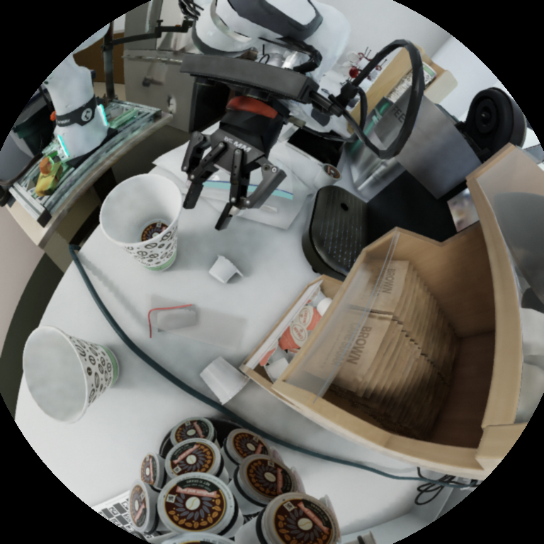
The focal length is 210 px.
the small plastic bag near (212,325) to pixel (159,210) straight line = 16.5 cm.
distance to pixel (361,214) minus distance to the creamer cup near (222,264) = 11.9 cm.
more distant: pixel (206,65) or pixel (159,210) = Pixel (159,210).
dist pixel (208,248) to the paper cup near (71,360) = 25.4 cm.
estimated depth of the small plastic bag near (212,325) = 25.6 cm.
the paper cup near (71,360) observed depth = 14.8 cm.
